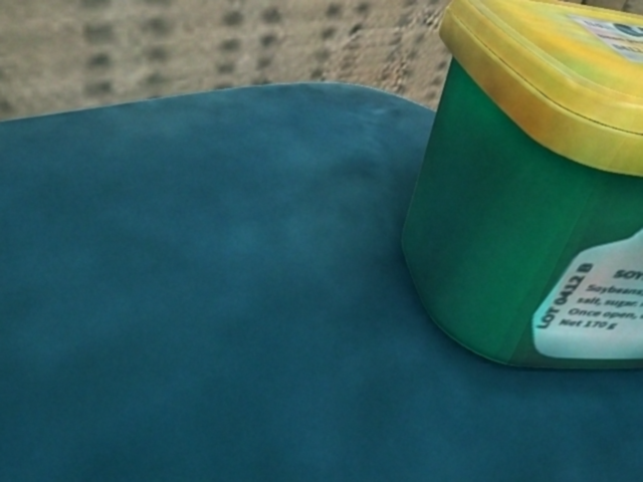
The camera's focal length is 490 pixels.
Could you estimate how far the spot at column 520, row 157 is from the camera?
9.0 cm
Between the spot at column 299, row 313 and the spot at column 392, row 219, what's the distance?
5.3 cm
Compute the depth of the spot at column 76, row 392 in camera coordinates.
9.4 cm
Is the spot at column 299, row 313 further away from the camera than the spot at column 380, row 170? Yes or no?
no
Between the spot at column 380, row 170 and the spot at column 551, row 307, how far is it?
8.8 cm
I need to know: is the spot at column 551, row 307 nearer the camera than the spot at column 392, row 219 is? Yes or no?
yes
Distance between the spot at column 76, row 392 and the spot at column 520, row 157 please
9.5 cm
